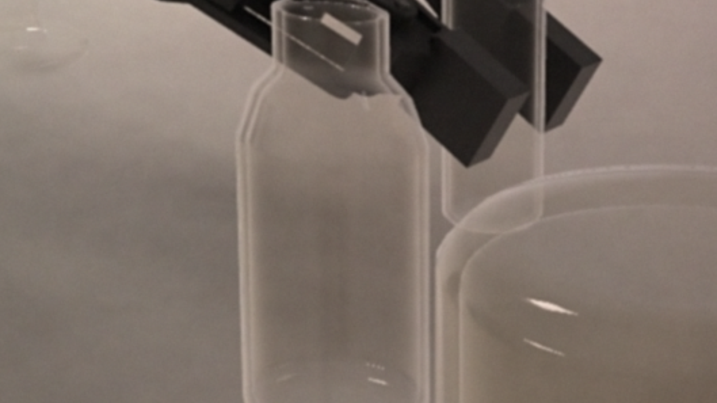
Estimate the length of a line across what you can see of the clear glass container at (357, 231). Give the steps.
Actual size: about 3.2 cm
Edge pixels: (238, 222), (429, 217)
Apparent size = sqrt((429 - 238)^2 + (222 - 217)^2) = 191 px
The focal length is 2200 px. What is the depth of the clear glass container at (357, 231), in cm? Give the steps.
Depth = focal length * actual size / apparent size = 2200 * 3.2 / 191 = 36.9 cm
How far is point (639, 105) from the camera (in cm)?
55.0
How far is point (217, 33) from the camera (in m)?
0.62
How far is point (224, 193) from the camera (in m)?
0.49
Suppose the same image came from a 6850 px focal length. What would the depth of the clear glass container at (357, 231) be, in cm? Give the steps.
Depth = focal length * actual size / apparent size = 6850 * 3.2 / 191 = 114.8 cm
